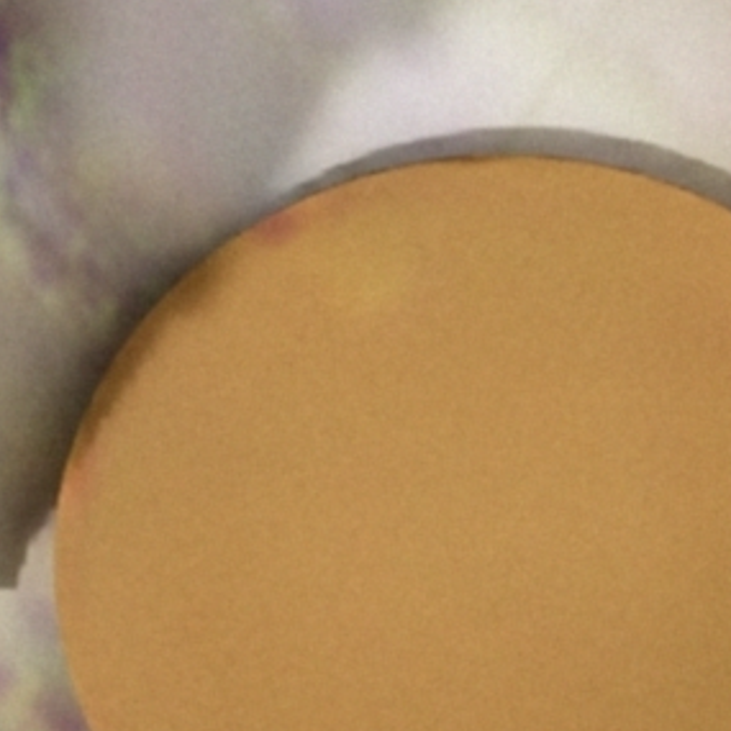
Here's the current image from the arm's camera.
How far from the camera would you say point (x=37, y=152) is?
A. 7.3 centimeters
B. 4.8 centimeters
A
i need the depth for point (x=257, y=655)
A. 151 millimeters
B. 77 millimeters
B
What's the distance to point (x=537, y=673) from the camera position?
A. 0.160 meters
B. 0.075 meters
B
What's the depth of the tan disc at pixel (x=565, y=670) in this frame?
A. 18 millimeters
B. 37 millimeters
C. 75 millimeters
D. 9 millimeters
C
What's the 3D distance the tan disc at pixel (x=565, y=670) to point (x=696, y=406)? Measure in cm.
1.9 centimeters
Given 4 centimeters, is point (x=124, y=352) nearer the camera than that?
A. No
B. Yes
A
